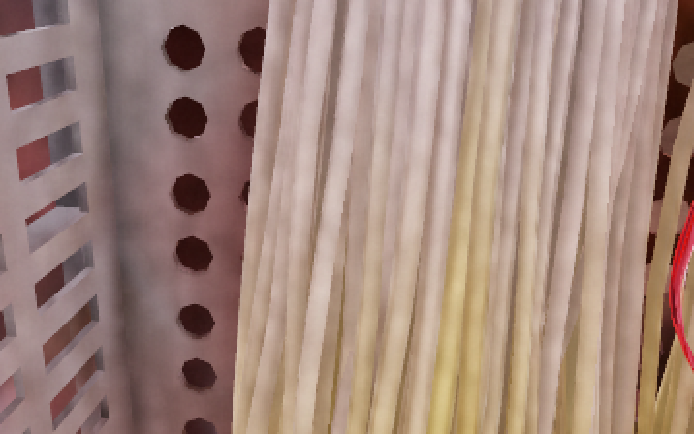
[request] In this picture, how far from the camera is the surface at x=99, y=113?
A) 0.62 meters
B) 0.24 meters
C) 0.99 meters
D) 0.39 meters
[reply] B
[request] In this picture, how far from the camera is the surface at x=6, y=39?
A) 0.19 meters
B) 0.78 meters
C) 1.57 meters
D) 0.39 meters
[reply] A
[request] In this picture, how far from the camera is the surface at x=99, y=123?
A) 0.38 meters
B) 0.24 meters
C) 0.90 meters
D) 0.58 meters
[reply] B
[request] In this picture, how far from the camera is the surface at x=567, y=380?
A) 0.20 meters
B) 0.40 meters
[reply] A
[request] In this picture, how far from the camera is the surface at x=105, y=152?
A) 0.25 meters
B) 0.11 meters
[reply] A
